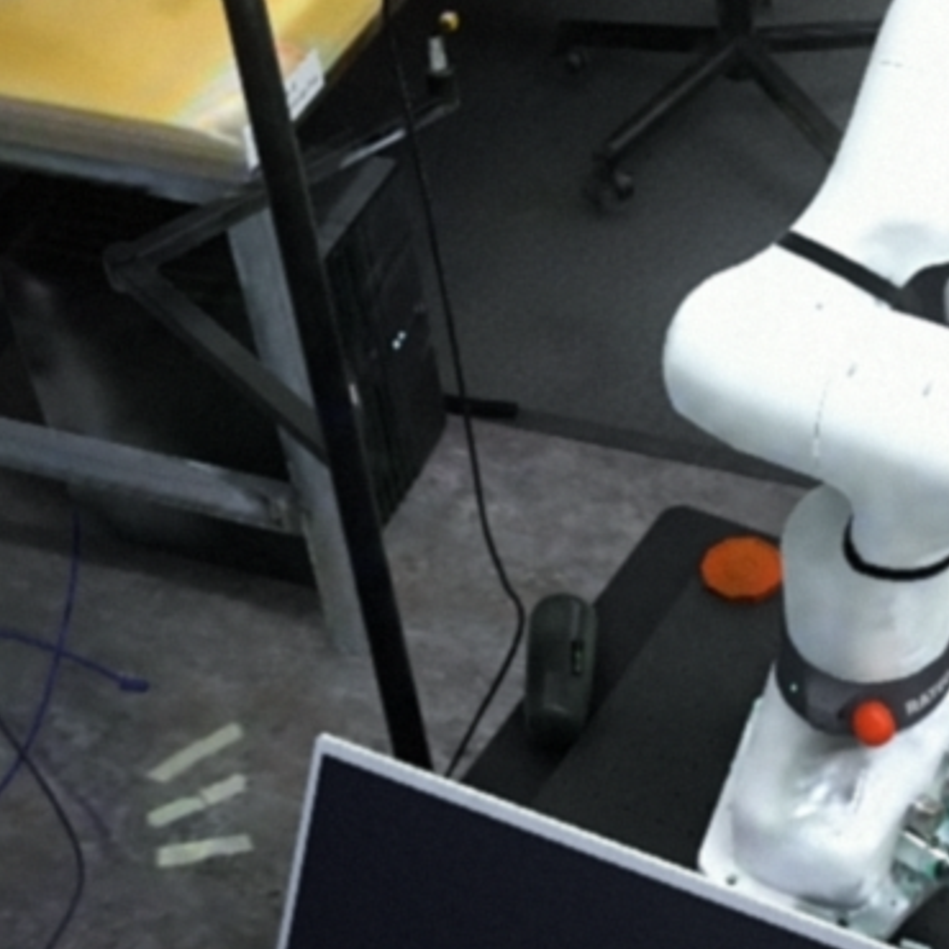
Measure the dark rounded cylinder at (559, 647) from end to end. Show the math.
Actual size ≈ 11.5 cm
Endpoints: (551, 744), (565, 593)
Size in the image = √((565 - 551)² + (744 - 593)²) = 152 px
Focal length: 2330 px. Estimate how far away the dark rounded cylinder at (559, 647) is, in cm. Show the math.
Distance = focal length × actual size / size in the image = 2330 × 11.5 / 152 = 176.3 cm
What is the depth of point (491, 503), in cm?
294.4
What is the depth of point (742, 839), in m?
1.513
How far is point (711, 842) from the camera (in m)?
1.546
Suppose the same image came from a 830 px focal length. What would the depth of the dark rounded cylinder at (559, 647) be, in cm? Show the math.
Distance = focal length × actual size / size in the image = 830 × 11.5 / 152 = 62.8 cm
